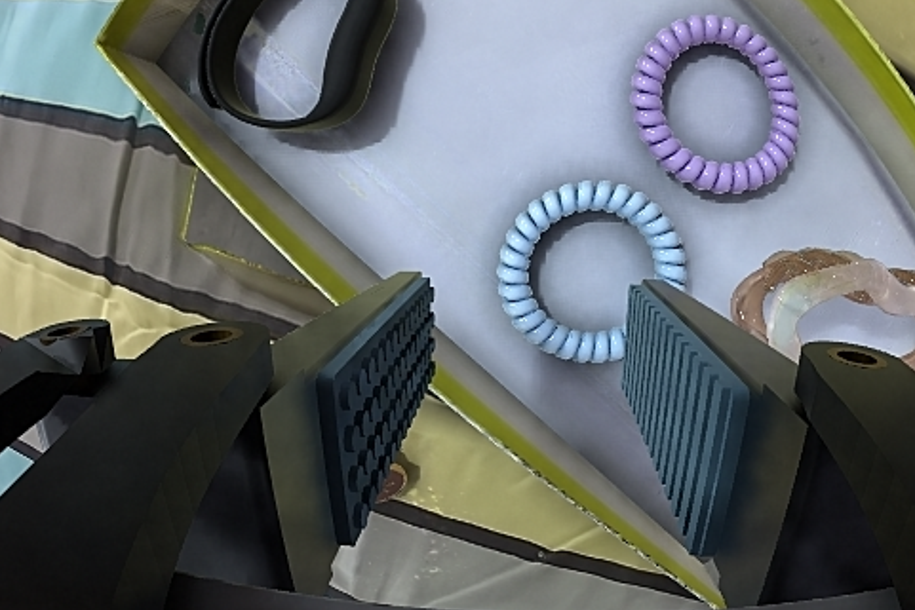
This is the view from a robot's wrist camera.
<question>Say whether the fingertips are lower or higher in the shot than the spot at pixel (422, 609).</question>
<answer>The fingertips are higher in the shot.</answer>
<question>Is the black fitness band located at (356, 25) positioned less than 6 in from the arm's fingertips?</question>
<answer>Yes</answer>
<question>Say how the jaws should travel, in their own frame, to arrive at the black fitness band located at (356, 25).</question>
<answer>In gripper coordinates, the offset from the fingertips to the black fitness band located at (356, 25) is 1.9 in left, 3.0 in up and 1.6 in forward.</answer>
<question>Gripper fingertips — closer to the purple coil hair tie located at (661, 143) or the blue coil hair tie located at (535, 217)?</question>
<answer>Pretty sure it's the blue coil hair tie.</answer>
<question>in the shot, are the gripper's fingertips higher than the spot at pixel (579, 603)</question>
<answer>Yes.</answer>
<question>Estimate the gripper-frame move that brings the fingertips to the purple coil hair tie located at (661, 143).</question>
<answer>It's 1.5 in right, 1.7 in up and 2.0 in forward in the gripper's frame.</answer>
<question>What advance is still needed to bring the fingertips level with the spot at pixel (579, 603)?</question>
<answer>The spot at pixel (579, 603): 2.4 in.</answer>
